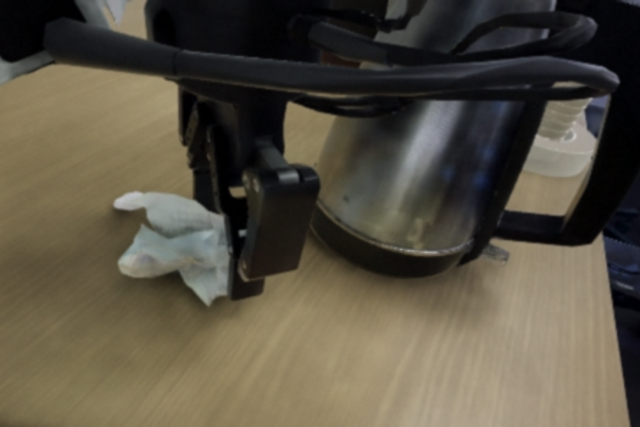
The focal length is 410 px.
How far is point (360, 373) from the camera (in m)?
0.249
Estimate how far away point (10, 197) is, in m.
0.316
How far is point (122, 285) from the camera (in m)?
0.271
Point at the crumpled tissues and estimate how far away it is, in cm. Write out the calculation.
Location: (197, 236)
Edges: (160, 274), (188, 199)
Apparent size = √((188 − 160)² + (274 − 199)²) = 80 px
Physical size ≈ 5.3 cm
Depth = focal length × physical size ÷ apparent size = 410 × 5.3 ÷ 80 = 27.2 cm
